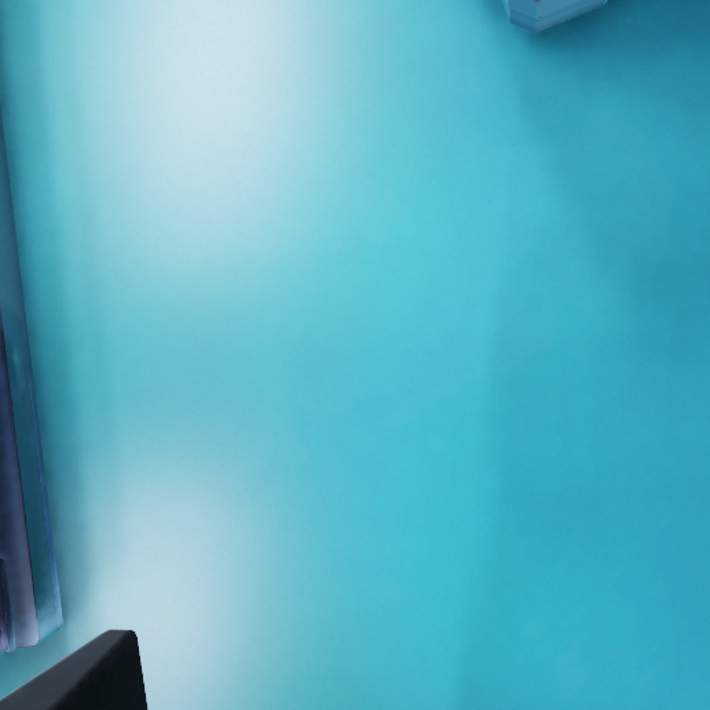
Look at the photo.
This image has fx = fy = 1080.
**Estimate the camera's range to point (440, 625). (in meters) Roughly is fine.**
0.21

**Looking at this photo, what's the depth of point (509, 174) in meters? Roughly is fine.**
0.21

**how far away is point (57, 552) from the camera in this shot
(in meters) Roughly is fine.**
0.23

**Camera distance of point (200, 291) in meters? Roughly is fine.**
0.22

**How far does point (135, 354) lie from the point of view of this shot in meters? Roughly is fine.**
0.22

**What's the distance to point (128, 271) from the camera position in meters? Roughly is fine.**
0.22

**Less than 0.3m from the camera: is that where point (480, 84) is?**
yes

